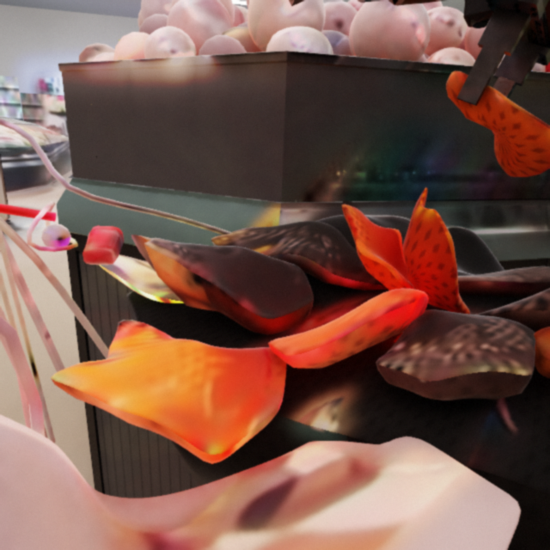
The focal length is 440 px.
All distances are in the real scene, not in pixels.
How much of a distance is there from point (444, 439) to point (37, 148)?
422 millimetres

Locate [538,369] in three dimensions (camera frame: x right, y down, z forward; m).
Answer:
(0.164, 0.059, 0.274)

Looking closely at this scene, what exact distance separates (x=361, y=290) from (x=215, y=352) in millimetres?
180

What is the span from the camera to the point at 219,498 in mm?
255

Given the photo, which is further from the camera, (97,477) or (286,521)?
(97,477)

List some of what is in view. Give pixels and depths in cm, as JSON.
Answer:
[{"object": "loose dark foam net", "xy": [456, 340], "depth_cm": 28.1}, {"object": "orange foam net", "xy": [427, 239], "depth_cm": 32.7}]

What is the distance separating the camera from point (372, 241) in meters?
0.386

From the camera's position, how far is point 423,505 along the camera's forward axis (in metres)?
0.216

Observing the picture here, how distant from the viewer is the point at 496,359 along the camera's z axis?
0.824 feet

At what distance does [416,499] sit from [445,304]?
0.563 feet

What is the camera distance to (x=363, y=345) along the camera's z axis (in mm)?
304

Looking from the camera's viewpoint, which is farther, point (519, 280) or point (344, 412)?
point (519, 280)

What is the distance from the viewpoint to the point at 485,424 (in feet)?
0.861

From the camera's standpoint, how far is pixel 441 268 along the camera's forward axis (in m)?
0.322

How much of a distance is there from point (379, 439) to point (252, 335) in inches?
5.60

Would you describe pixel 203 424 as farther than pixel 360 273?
No

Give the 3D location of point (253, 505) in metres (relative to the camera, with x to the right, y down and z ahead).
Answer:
(-0.012, 0.128, 0.244)

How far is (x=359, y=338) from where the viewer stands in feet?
0.961
